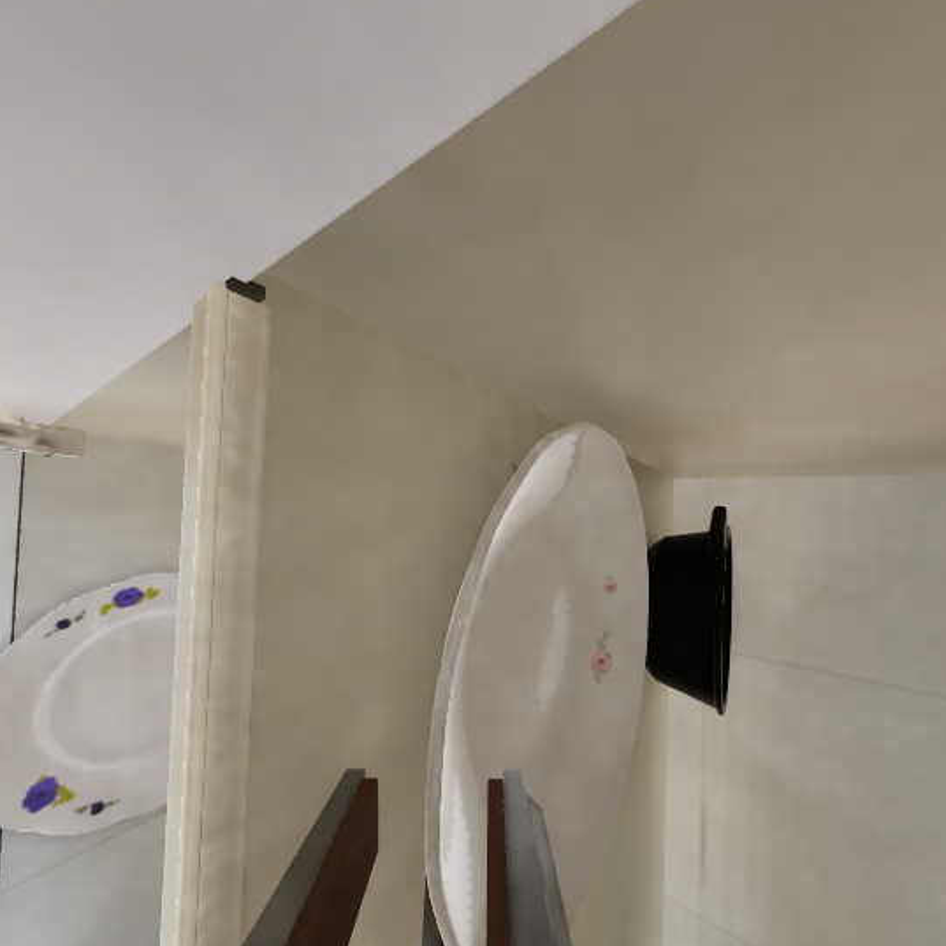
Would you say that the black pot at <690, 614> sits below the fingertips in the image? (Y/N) N.
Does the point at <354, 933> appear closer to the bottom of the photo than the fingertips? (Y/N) Y.
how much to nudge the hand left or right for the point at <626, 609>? Right 3.6 inches.
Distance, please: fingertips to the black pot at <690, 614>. 11.4 inches.
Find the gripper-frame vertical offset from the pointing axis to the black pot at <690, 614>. Down 1.4 inches.
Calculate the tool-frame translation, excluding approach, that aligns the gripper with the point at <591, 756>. Right 2.5 inches / down 2.7 inches.
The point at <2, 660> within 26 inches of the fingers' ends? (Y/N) Y.
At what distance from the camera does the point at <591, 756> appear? 7.4 inches.
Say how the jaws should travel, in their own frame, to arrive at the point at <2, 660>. Left 12.6 inches / down 2.0 inches / forward 7.0 inches.
